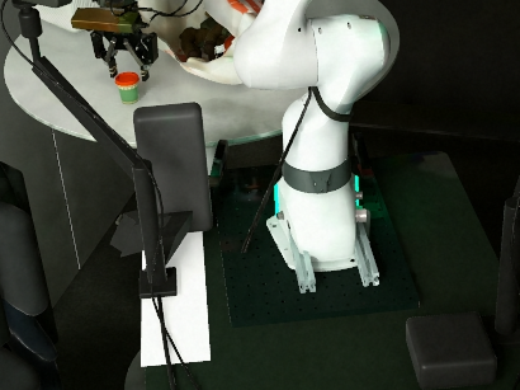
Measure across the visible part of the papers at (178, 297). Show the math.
True span ≈ 7.5 cm
Edge pixels: (162, 298), (206, 296)
Span in the image = √((206 − 162)² + (298 − 296)²) = 44 px
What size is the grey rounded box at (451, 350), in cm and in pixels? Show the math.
True span ≈ 12.0 cm
Edge pixels: (409, 354), (492, 347)
Span in the image = √((492 − 409)² + (354 − 347)²) = 83 px
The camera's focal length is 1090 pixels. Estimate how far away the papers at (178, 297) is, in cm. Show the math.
Distance from the camera = focal length × true span / span in the image = 1090 × 7.5 / 44 = 185.8 cm
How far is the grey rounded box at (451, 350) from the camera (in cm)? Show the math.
Distance from the camera = focal length × true span / span in the image = 1090 × 12.0 / 83 = 157.6 cm
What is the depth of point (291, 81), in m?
1.754
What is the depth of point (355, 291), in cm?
178.2
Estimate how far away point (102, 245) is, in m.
3.753
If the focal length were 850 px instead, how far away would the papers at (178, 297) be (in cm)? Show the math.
Distance from the camera = focal length × true span / span in the image = 850 × 7.5 / 44 = 144.9 cm
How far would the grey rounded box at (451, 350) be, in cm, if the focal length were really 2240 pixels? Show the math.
Distance from the camera = focal length × true span / span in the image = 2240 × 12.0 / 83 = 323.9 cm
